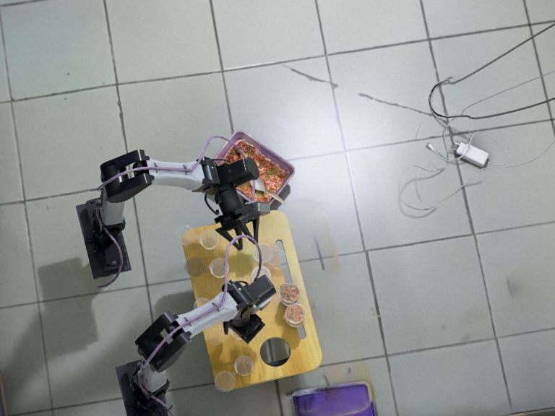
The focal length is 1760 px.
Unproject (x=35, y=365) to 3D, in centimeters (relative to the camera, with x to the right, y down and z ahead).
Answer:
(-65.9, 42.9, 477.3)

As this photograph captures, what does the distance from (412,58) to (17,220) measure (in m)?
1.226

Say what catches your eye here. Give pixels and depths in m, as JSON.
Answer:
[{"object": "white charger plug", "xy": [475, 156], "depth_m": 4.967}, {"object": "clear plastic cup", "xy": [243, 365], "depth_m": 4.561}, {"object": "empty cup", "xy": [193, 270], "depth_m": 4.612}]

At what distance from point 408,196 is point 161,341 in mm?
1086

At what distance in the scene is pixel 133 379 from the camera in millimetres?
4427

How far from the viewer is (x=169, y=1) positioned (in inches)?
201.54

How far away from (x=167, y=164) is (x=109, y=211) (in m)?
0.225

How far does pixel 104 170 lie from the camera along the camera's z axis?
14.074ft

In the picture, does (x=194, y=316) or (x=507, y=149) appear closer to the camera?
(x=194, y=316)

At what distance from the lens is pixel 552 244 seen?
4.921 meters

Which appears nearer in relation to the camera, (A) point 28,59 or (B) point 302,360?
(B) point 302,360

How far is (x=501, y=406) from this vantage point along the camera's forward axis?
4773mm

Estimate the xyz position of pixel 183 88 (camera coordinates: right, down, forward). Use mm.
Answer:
(-271, -343, 5036)

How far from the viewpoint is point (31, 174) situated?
194.60 inches

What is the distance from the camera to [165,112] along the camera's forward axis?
501.2cm

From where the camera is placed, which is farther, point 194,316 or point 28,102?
point 28,102

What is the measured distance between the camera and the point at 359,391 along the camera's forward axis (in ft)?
15.645

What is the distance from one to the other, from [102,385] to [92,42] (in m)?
1.011
